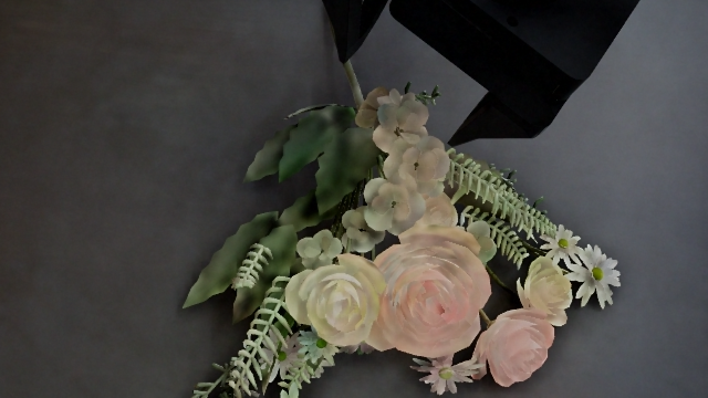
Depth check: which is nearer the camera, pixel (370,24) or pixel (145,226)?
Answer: pixel (370,24)
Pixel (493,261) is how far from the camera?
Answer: around 450 mm
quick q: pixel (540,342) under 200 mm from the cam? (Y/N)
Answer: N
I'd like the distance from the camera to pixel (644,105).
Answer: around 514 mm
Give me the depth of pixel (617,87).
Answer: around 524 mm
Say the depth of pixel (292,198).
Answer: around 482 mm
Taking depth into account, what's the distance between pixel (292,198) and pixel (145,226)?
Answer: around 87 mm
